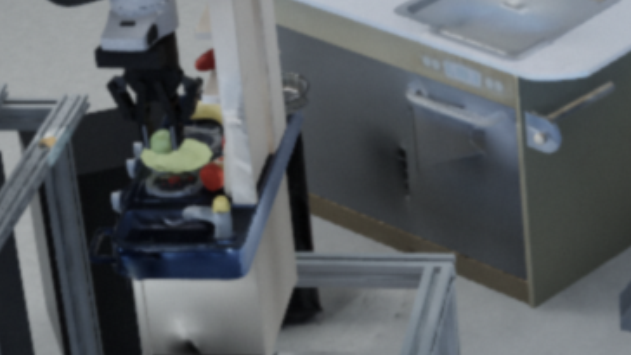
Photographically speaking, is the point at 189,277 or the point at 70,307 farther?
the point at 70,307

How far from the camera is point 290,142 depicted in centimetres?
397.3

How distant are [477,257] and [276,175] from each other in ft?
2.441

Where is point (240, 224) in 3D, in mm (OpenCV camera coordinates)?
(-99, 62, 3719)

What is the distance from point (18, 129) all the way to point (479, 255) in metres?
0.843

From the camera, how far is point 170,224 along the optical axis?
3.773 meters

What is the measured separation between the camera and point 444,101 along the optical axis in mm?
4438

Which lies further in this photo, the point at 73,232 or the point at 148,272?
the point at 73,232

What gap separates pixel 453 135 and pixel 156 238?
0.836 metres

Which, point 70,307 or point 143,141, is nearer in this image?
point 143,141

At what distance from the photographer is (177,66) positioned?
3773 mm

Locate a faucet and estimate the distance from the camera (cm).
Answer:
(226, 227), 367.3 cm

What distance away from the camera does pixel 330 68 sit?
4.613 meters

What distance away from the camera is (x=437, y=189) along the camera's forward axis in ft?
14.900

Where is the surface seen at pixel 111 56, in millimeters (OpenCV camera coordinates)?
(-268, -160, 3709)

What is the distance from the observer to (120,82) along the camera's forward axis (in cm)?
380.8

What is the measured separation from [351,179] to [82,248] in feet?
2.089

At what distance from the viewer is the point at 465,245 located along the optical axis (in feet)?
14.925
